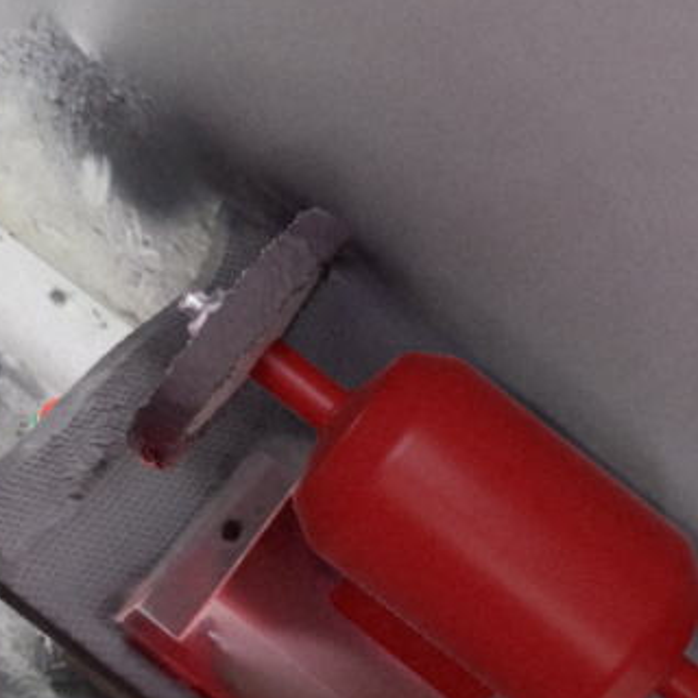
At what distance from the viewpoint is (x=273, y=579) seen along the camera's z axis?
0.67m

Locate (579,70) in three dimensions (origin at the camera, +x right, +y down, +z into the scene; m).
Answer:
(0.099, -0.119, 0.619)

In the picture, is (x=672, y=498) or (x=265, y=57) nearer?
(x=265, y=57)

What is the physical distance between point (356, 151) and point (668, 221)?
15.9 cm

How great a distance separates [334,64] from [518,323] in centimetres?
15.7

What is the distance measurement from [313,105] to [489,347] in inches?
6.03

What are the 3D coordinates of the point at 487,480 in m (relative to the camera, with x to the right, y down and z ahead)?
(0.058, 0.055, 0.603)

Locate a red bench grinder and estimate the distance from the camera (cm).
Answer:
[500,648], 61.0 cm

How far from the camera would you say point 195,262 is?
819 millimetres

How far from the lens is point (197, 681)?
0.71 m

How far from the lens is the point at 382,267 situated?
74.9 centimetres

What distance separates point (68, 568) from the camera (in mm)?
712

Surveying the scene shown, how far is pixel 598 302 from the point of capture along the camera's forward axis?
0.69 meters

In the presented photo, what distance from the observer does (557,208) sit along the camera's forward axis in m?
0.67

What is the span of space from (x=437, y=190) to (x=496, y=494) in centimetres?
16.9

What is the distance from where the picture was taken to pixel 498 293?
72.1 cm
